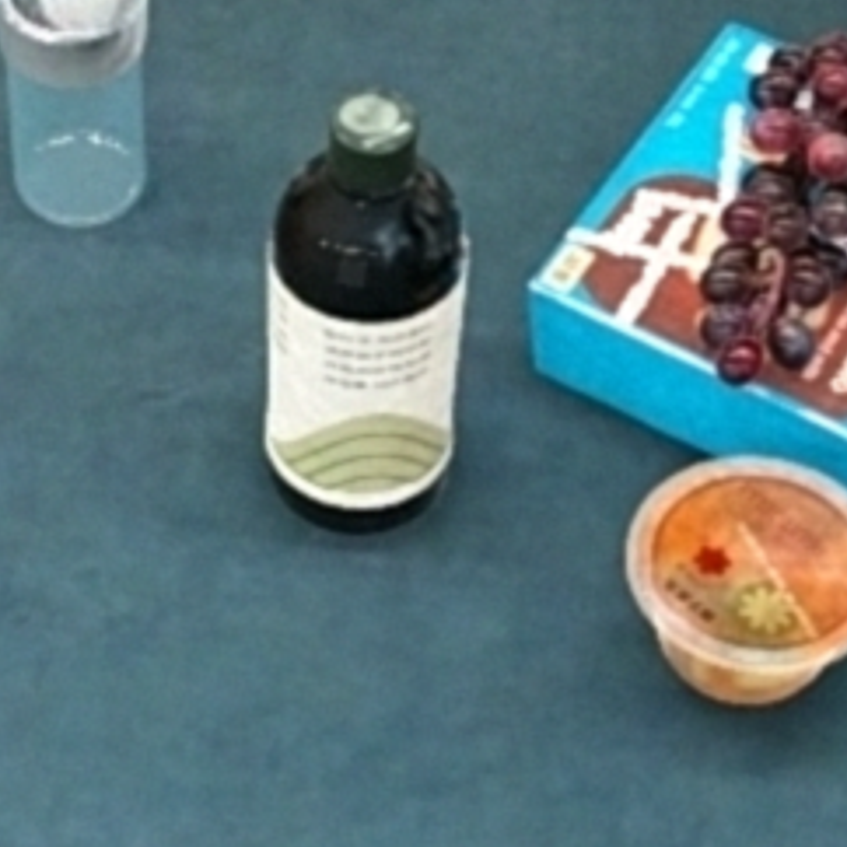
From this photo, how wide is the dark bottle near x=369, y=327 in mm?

65

